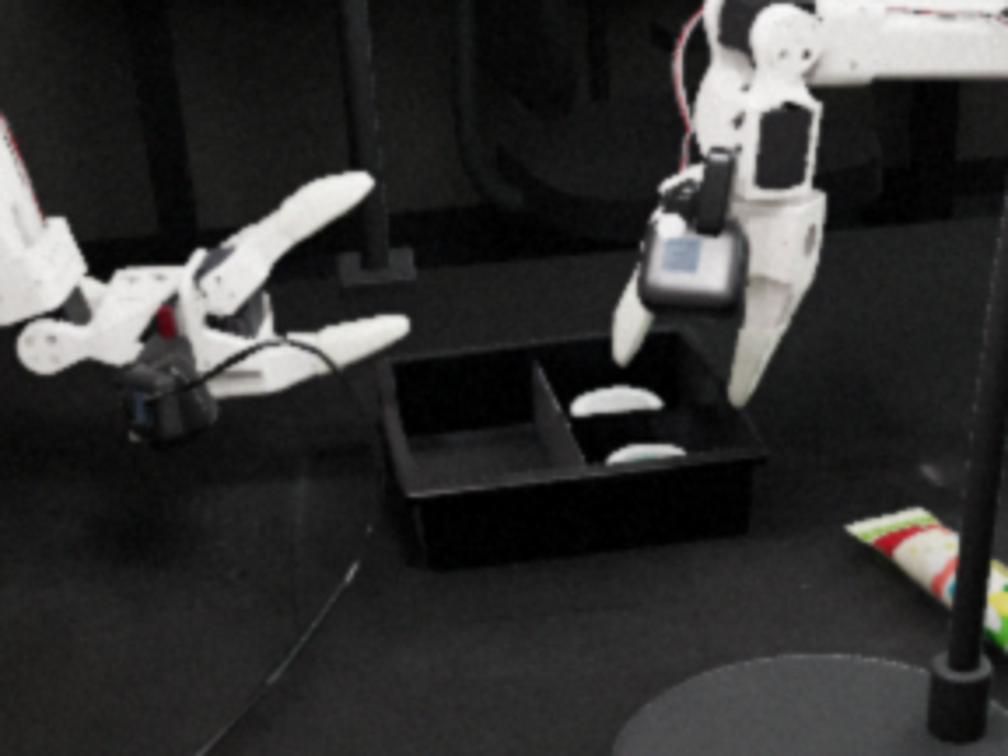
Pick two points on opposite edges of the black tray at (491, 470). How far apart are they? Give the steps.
Physical size ≈ 17.2 cm
Edges: (392, 467), (751, 424)
Size in pixels = √((751 - 392)² + (467 - 424)²) = 362 px
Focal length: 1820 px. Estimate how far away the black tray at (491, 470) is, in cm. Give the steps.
Depth = focal length × physical size / size in pixels = 1820 × 17.2 / 362 = 86.5 cm
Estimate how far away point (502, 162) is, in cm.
246.8
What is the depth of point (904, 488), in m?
0.89
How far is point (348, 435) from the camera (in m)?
0.99
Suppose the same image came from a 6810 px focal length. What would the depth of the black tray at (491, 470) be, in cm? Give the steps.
Depth = focal length × physical size / size in pixels = 6810 × 17.2 / 362 = 323.6 cm
